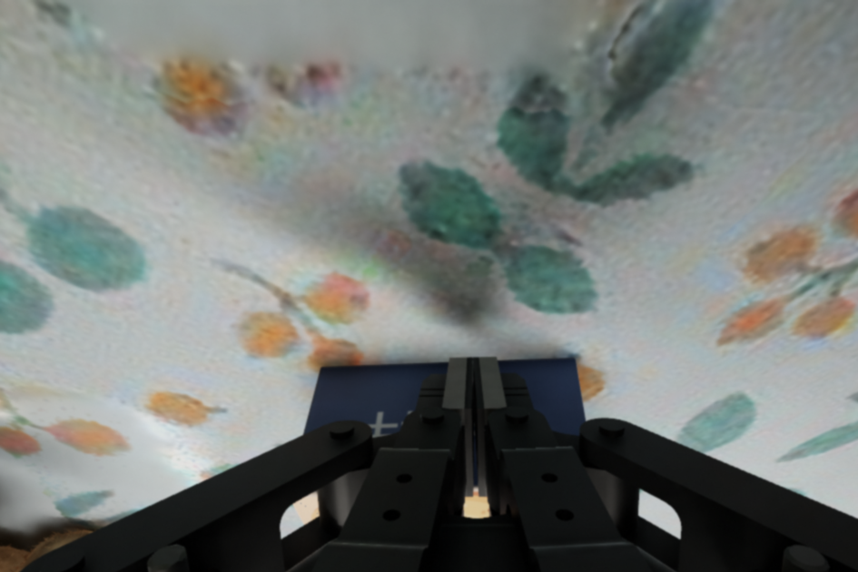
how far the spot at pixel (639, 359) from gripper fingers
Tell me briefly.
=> 7.1cm.
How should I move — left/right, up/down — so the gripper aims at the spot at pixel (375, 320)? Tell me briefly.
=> 3.1cm to the left and 1.5cm up, roughly.
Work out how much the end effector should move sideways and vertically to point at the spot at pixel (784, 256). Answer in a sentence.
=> You'd go 8.9cm to the right and 3.8cm up.
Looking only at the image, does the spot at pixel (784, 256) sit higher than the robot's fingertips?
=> Yes.
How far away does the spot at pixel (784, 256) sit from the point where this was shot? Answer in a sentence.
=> The camera is 15.6cm from the spot at pixel (784, 256).
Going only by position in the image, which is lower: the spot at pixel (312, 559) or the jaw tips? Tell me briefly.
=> In the image, the spot at pixel (312, 559) appears lower than the jaw tips.
